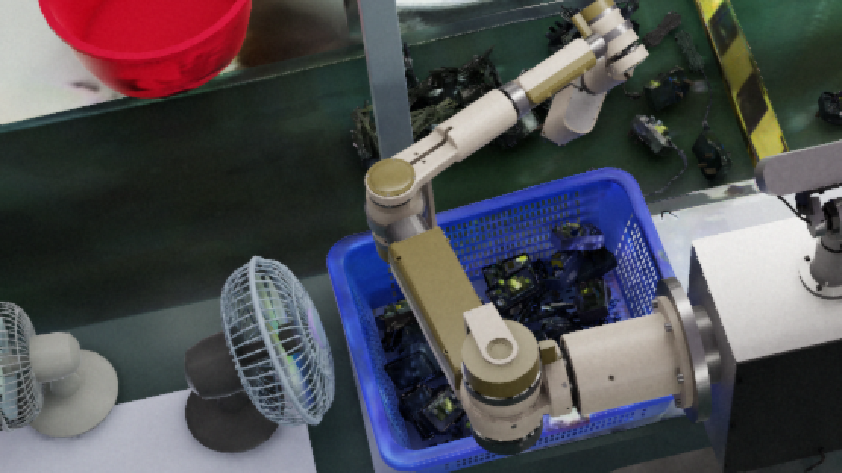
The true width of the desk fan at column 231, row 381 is 20 cm.
